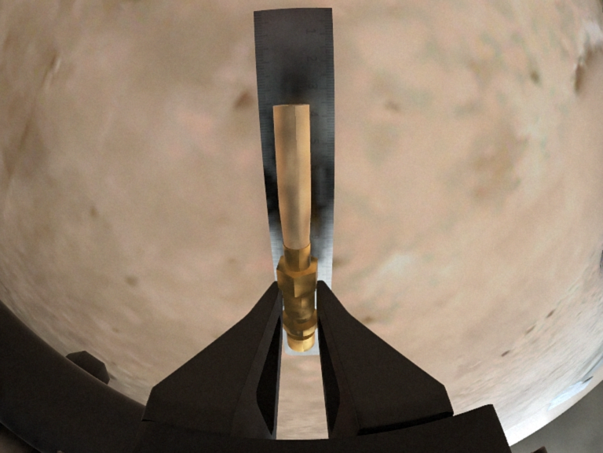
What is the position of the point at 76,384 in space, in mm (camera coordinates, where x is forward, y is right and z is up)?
(92, -130, -91)

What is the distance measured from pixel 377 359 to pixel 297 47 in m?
0.098

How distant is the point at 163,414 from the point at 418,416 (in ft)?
0.151

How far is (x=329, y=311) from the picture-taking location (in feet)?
0.261

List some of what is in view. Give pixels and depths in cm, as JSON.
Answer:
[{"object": "brass fitting", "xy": [295, 223], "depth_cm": 8.6}]

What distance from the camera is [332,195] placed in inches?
4.20

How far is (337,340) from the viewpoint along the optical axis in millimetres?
62

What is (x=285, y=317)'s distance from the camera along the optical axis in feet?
0.372

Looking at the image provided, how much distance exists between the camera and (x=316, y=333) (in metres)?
0.150

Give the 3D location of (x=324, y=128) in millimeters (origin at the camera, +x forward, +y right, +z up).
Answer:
(93, 9, 36)

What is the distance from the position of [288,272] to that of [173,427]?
6.7cm

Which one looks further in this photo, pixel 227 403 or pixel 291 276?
pixel 291 276

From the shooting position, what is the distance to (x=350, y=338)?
0.205 feet

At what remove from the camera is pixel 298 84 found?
8.5 centimetres

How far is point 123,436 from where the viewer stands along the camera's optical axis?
3.56 inches

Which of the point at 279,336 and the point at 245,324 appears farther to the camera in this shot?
the point at 279,336

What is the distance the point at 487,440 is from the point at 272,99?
11.2 cm
